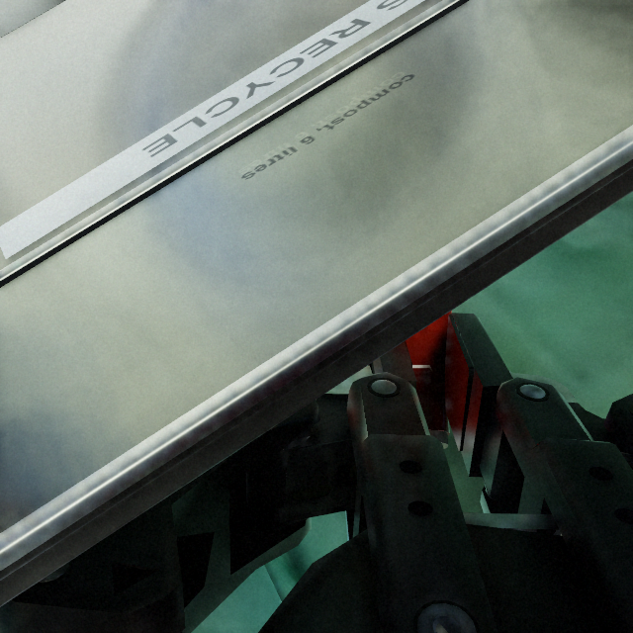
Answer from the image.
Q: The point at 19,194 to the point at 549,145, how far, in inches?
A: 3.5 in.
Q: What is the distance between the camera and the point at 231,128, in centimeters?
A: 10.3 cm.
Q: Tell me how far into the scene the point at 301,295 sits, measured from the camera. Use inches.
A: 2.7 in.
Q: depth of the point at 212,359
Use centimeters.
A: 6.7 cm.
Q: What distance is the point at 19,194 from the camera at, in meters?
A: 0.118 m.
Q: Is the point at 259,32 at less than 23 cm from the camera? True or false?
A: True.
